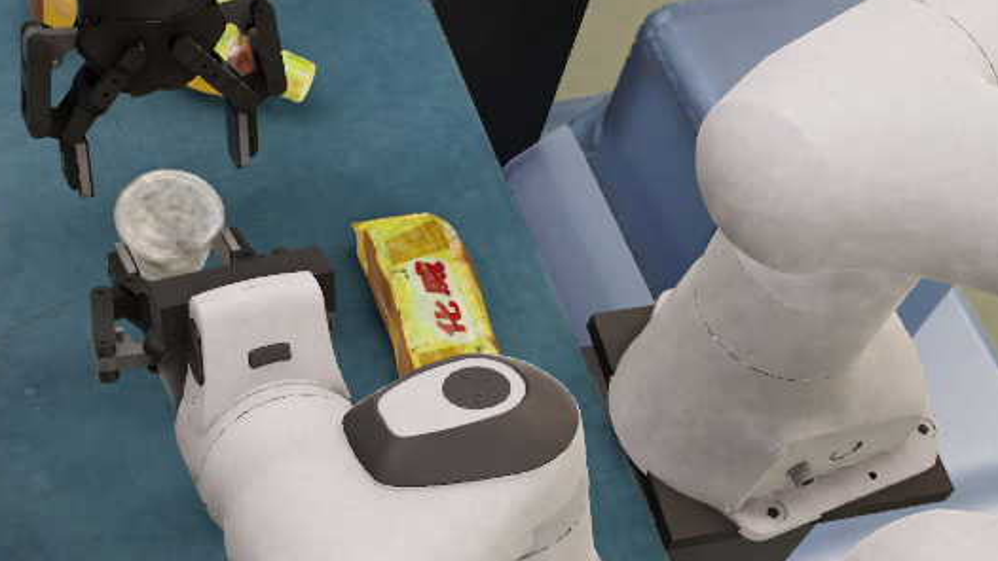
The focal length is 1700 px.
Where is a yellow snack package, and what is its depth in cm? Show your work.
Position in the image: (401, 256)
Endpoints: (377, 305), (476, 273)
Size in the image = √((476 − 377)² + (305 − 273)²) = 104 px
Real size ≈ 6.9 cm
Depth = focal length × real size / size in the image = 1700 × 6.9 / 104 = 112.8 cm
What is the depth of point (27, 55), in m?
0.91
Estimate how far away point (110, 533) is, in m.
1.04
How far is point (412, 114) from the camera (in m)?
1.25
